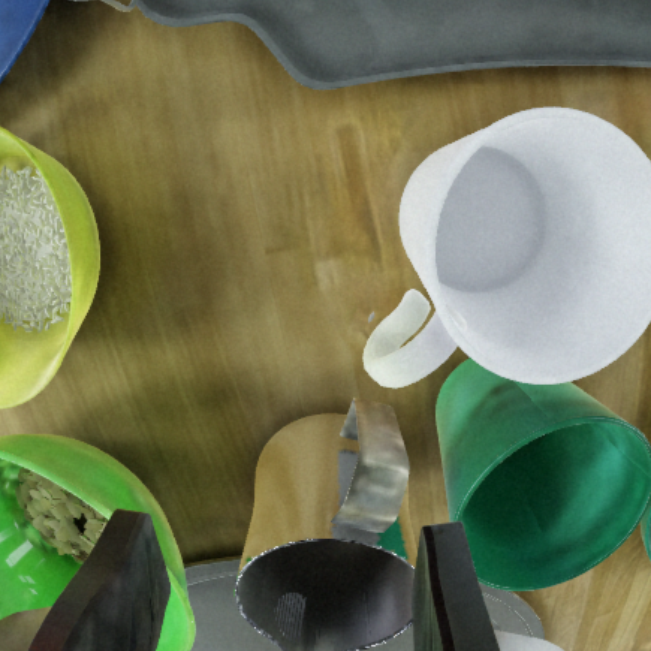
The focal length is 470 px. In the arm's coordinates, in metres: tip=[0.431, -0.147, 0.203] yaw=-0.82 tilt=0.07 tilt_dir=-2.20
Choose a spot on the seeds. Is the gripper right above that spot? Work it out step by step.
Seeds: pixel (23, 494)
Spot straight below the gripper: (314, 333)
Offset right in the picture ≈ -0.170 m
Offset up in the picture ≈ -0.087 m
Picture right, in the arm's axes = (cos(yaw), sin(yaw)) = (cos(-0.82), sin(-0.82)) = (0.682, -0.731)
Picture up, in the arm's axes = (-sin(yaw), cos(yaw)) = (0.731, 0.682)
Move = offset right × picture right + offset up × picture up = -0.170 × (0.682, -0.731) + (-0.087) × (0.731, 0.682) = (-0.180, 0.065) m
Goal = tip + move = (0.431, -0.147) + (-0.180, 0.065) = (0.251, -0.082) m
Distance to move = √((-0.180)² + 0.065²) = 0.191 m
Lined up (within 0.02 m)? 0.191 ≥ 0.02, so no
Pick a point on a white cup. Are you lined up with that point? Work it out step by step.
White cup: pixel (572, 256)
Spot straight below the gripper: (314, 333)
Offset right in the picture ≈ 0.096 m
Offset up in the picture ≈ 0.042 m
Picture right, in the arm's axes = (cos(yaw), sin(yaw)) = (cos(-0.82), sin(-0.82)) = (0.682, -0.731)
Picture up, in the arm's axes = (-sin(yaw), cos(yaw)) = (0.731, 0.682)
Move = offset right × picture right + offset up × picture up = 0.096 × (0.682, -0.731) + 0.042 × (0.731, 0.682) = (0.096, -0.042) m
Goal = tip + move = (0.431, -0.147) + (0.096, -0.042) = (0.527, -0.189) m
Distance to move = √(0.096² + (-0.042)²) = 0.105 m
Lined up (within 0.02 m)? 0.105 ≥ 0.02, so no
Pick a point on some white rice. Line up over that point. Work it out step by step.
White rice: pixel (27, 220)
Spot straight below the gripper: (314, 333)
Offset right in the picture ≈ -0.132 m
Offset up in the picture ≈ 0.058 m
Picture right, in the arm's axes = (cos(yaw), sin(yaw)) = (cos(-0.82), sin(-0.82)) = (0.682, -0.731)
Picture up, in the arm's axes = (-sin(yaw), cos(yaw)) = (0.731, 0.682)
Move = offset right × picture right + offset up × picture up = -0.132 × (0.682, -0.731) + 0.058 × (0.731, 0.682) = (-0.048, 0.136) m
Goal = tip + move = (0.431, -0.147) + (-0.048, 0.136) = (0.383, -0.011) m
Distance to move = √((-0.048)² + 0.136²) = 0.144 m
Lined up already (within 0.02 m)? 0.144 ≥ 0.02, so no
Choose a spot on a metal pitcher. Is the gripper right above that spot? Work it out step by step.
Metal pitcher: pixel (324, 555)
Spot straight below the gripper: (314, 333)
Offset right in the picture ≈ 0.002 m
Offset up in the picture ≈ -0.103 m
Picture right, in the arm's axes = (cos(yaw), sin(yaw)) = (cos(-0.82), sin(-0.82)) = (0.682, -0.731)
Picture up, in the arm's axes = (-sin(yaw), cos(yaw)) = (0.731, 0.682)
Move = offset right × picture right + offset up × picture up = 0.002 × (0.682, -0.731) + (-0.103) × (0.731, 0.682) = (-0.074, -0.072) m
Goal = tip + move = (0.431, -0.147) + (-0.074, -0.072) = (0.357, -0.219) m
Distance to move = √((-0.074)² + (-0.072)²) = 0.103 m
Lined up (within 0.02 m)? 0.103 ≥ 0.02, so no
